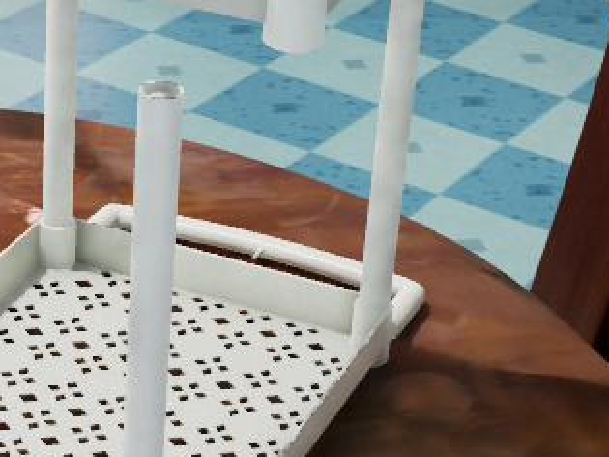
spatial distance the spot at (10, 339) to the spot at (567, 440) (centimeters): 28
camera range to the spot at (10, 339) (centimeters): 108
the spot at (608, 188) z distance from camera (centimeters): 118
